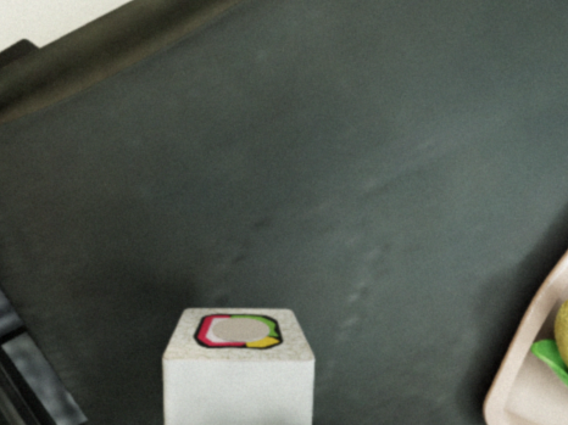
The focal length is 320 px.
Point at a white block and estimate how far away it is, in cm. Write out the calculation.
Position in the image: (261, 365)
Opposite edges: (163, 372), (314, 374)
Apparent size = √((314 - 163)² + (374 - 372)²) = 151 px
Physical size ≈ 3.7 cm
Depth = focal length × physical size / apparent size = 320 × 3.7 / 151 = 7.8 cm
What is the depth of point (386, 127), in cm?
15.2
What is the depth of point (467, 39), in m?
0.146
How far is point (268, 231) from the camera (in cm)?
16.1
